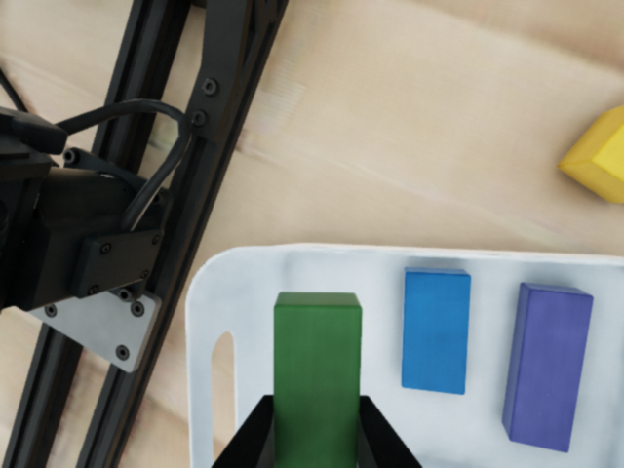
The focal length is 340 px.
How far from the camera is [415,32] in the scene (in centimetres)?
17.1

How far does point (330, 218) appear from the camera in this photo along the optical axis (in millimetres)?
191

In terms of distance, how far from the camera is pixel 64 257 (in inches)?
5.01

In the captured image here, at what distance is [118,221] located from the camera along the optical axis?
149mm

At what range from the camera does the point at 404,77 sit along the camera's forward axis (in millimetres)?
174

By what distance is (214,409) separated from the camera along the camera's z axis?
0.221 metres

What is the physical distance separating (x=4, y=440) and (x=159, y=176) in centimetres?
28.1

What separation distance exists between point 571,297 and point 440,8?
14.9cm

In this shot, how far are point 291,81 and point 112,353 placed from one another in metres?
0.189

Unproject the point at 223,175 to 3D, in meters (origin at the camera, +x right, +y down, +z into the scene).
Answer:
(-0.052, -0.034, 0.200)

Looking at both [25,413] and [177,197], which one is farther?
[25,413]

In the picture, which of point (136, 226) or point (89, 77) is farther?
point (89, 77)

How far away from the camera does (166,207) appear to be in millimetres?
170

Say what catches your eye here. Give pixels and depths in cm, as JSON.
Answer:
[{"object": "green long block", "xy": [311, 438], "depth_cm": 10.0}, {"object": "blue block", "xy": [422, 325], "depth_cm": 16.8}]

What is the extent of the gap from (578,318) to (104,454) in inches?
11.09

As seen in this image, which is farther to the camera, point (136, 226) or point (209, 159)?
point (209, 159)

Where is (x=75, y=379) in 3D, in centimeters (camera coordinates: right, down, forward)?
(-17.0, 10.5, 24.5)

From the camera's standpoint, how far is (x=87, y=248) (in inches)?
5.20
